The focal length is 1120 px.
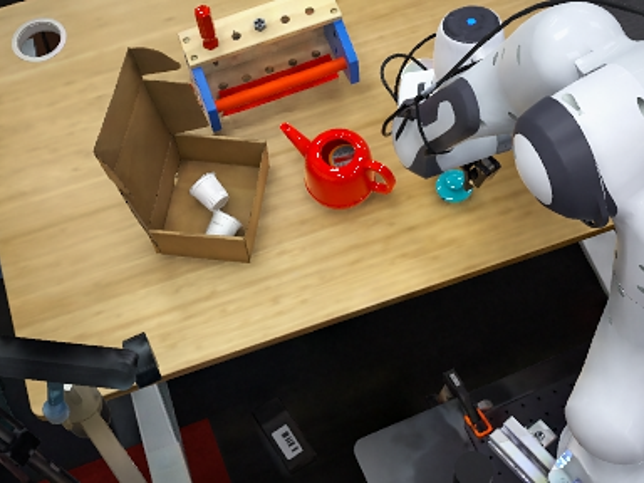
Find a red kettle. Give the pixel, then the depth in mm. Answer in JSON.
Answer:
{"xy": [346, 192], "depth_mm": 1659}

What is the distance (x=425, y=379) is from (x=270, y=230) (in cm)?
86.1

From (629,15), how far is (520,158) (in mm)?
749

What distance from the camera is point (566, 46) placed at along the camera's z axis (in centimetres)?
100.8

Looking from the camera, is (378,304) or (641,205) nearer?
(641,205)

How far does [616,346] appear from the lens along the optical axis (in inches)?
43.76

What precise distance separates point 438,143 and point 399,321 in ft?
4.22

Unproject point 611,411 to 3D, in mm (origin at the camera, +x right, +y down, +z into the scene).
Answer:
(292, 172, 1130)

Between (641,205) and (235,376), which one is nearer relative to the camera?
(641,205)

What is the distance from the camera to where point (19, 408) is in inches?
97.13

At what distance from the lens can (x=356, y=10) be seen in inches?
74.11

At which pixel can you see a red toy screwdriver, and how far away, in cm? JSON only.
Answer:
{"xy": [208, 24], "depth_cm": 166.3}

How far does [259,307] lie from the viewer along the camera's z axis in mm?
1635

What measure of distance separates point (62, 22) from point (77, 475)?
99.2 cm

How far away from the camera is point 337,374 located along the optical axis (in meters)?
2.46

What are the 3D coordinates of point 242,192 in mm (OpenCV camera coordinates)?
(-123, -76, 1726)

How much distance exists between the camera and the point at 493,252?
1652mm

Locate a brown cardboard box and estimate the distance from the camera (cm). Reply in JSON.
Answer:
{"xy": [160, 111], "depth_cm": 164.5}

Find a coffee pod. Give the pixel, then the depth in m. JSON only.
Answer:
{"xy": [207, 185], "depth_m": 1.686}

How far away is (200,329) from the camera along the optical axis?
1.62 metres

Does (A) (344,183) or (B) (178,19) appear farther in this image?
(B) (178,19)
